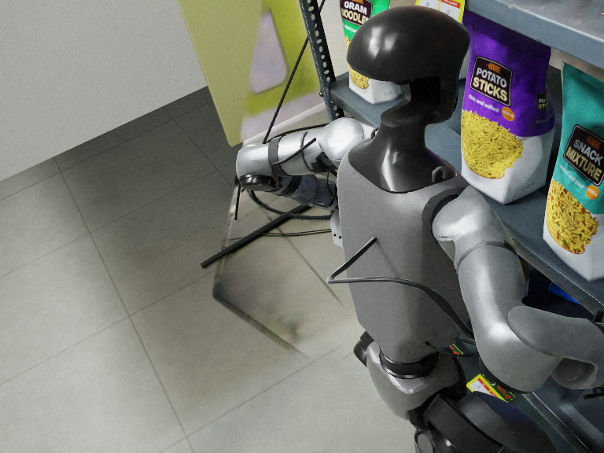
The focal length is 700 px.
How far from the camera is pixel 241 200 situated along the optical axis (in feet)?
9.245

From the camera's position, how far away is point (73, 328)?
8.085 feet

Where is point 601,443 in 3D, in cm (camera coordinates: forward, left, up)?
(118.8, -51.0, -36.9)

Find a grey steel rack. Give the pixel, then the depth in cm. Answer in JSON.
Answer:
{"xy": [331, 116], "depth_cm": 160.3}

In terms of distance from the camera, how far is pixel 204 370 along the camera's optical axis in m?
2.173

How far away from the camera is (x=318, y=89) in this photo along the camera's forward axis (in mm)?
3212

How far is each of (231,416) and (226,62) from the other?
5.082 ft

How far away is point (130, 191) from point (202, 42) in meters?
0.725

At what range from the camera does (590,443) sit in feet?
3.913

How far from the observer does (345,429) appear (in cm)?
189.1

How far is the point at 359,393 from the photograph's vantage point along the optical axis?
1.970 m

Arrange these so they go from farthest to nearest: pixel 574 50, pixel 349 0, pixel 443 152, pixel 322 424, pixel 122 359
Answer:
pixel 122 359, pixel 322 424, pixel 349 0, pixel 443 152, pixel 574 50

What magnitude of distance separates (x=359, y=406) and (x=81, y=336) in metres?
1.050

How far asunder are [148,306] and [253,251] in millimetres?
423

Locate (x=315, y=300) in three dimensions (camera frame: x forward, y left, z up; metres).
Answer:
(2.288, -0.045, -0.244)

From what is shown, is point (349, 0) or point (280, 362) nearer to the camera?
point (349, 0)

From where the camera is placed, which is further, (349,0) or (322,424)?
(322,424)

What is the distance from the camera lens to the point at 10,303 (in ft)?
8.709
